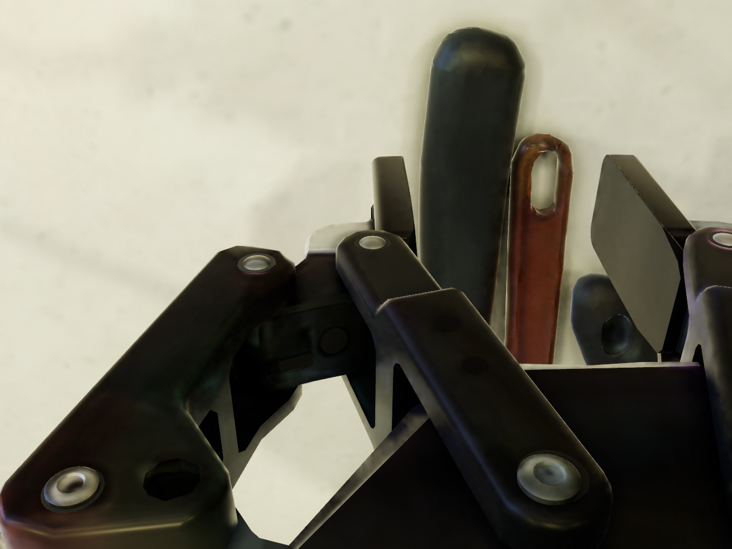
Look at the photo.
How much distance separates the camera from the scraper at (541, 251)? roughly 27.0 cm
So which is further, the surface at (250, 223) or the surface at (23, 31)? the surface at (250, 223)
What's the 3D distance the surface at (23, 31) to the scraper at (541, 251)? roughly 18.4 cm
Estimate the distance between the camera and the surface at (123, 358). roughly 9.8 cm
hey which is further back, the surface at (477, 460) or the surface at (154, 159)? the surface at (154, 159)
